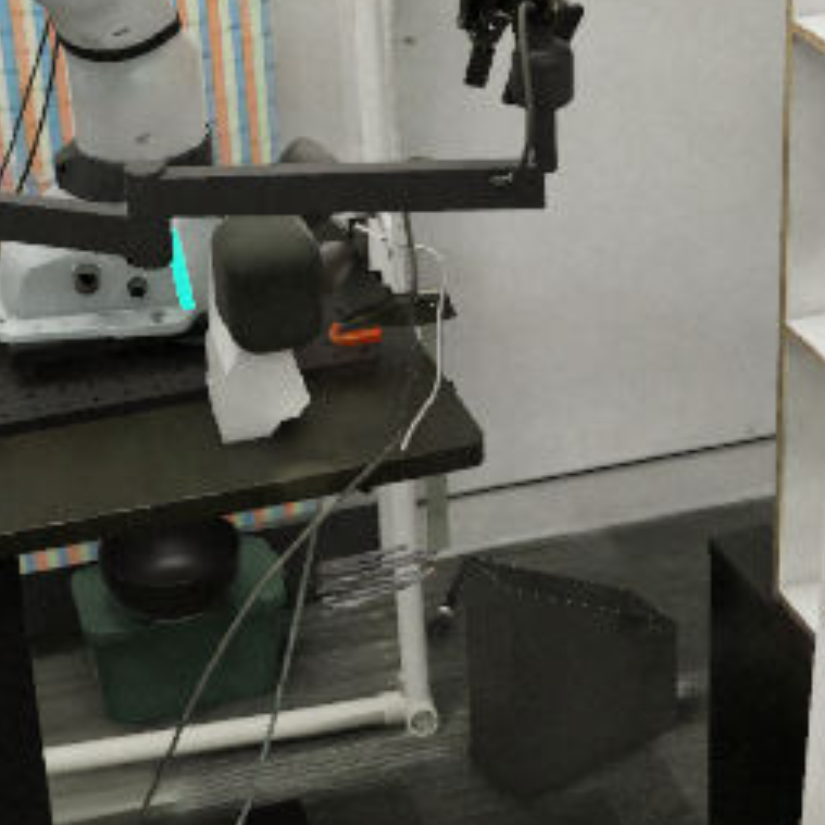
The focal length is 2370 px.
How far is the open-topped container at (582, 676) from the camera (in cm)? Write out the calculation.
Actual span ≈ 24.2 cm
Opposite edges: (570, 577), (570, 779)
Apparent span = 779 - 577 = 202 px
Depth = focal length * actual span / apparent span = 2370 * 24.2 / 202 = 283.9 cm
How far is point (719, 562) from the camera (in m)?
2.443
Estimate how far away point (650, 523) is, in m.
3.394
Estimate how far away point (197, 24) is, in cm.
286.0
